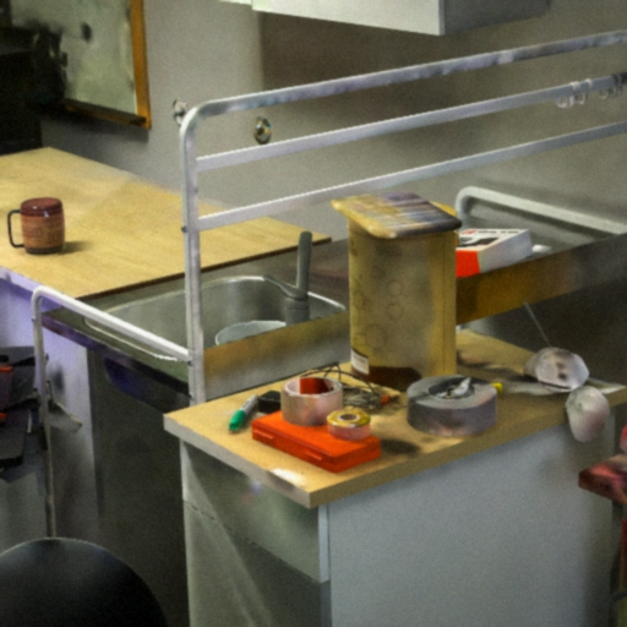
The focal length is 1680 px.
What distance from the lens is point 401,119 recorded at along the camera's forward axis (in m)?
2.974

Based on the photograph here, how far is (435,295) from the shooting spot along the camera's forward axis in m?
2.739

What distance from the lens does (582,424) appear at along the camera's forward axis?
2675 millimetres

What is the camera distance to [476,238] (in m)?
3.344

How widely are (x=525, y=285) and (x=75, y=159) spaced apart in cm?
161.1

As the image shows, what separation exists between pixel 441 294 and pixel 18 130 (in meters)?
2.795

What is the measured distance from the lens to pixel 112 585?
215.3 centimetres

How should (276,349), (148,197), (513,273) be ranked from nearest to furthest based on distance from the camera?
(276,349)
(513,273)
(148,197)

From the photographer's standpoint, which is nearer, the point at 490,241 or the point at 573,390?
the point at 573,390

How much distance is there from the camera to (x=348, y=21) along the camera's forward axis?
11.754 feet

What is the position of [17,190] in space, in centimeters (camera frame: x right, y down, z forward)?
(-73.1, -30.4, 415.4)

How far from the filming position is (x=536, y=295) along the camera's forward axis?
3.314m

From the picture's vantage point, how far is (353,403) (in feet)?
8.862

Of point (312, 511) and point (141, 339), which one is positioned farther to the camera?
point (141, 339)

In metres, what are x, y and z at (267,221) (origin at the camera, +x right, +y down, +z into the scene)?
(-0.104, -0.210, 3.822)

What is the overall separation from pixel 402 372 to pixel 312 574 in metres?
0.425

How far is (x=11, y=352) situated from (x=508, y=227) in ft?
3.692

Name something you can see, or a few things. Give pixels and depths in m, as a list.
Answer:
- yellow tape roll (348, 425): 2.502 m
- orange case (290, 440): 2.527 m
